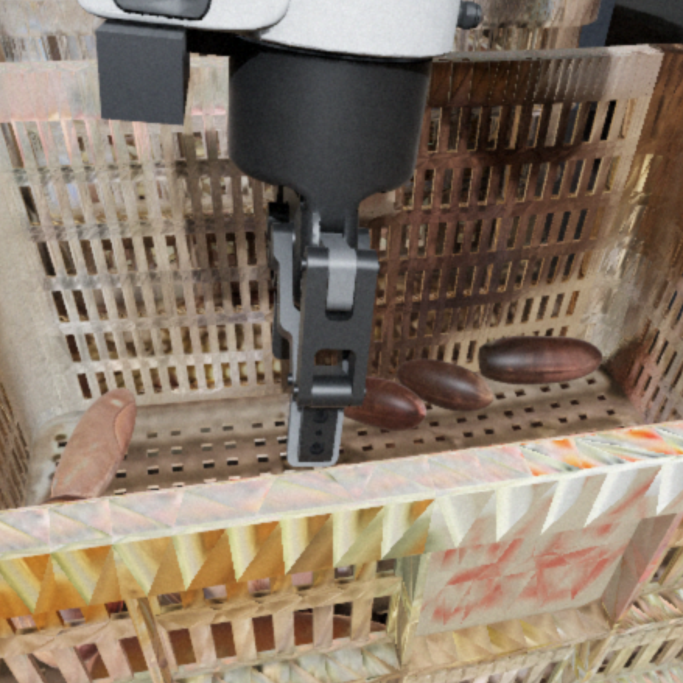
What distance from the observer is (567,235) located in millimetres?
580

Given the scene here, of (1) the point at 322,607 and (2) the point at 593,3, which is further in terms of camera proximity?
(2) the point at 593,3

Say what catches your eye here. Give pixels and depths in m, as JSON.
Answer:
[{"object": "unpeeled sweet potato", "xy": [543, 367], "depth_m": 0.599}]

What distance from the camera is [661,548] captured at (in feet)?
0.780

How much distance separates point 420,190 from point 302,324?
0.304m

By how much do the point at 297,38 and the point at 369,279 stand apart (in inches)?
3.10

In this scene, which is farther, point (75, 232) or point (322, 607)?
point (75, 232)

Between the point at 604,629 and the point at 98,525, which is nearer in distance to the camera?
the point at 98,525

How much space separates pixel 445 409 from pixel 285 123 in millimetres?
399

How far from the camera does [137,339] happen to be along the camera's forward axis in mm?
565

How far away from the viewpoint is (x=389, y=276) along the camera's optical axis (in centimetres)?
56.9

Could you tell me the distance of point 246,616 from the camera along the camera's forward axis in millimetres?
236

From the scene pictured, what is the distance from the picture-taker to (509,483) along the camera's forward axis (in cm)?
19.6

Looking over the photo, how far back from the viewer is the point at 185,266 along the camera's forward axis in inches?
20.97

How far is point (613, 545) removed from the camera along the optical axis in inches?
9.98

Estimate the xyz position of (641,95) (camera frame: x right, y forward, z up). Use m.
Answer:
(0.212, 0.521, 0.173)

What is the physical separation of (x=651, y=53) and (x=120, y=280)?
40.1 centimetres

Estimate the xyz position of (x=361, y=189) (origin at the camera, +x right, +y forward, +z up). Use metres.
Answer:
(0.007, 0.267, 0.055)
